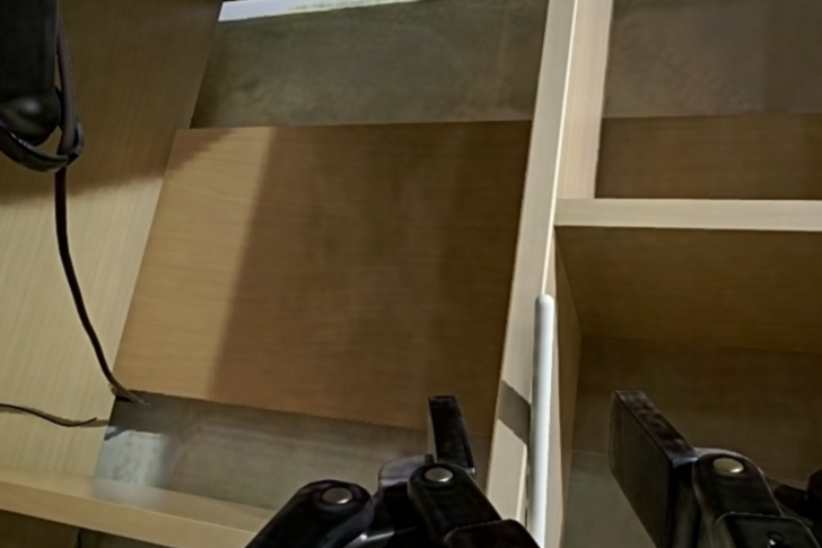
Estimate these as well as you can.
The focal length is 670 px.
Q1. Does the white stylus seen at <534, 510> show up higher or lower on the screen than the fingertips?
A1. lower

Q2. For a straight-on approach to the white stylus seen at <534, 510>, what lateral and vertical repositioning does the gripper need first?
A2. right: 33 millimetres / down: 110 millimetres

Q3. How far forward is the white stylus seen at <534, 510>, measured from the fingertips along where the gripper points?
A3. 133 millimetres

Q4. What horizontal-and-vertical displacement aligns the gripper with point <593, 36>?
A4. right: 111 millimetres / up: 130 millimetres

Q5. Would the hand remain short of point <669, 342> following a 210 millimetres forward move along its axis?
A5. yep

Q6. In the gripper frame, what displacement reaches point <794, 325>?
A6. right: 236 millimetres / down: 62 millimetres / forward: 275 millimetres

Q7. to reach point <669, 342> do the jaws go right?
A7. yep

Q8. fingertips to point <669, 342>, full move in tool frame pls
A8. right: 186 millimetres / down: 101 millimetres / forward: 355 millimetres

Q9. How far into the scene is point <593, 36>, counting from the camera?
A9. 489 millimetres

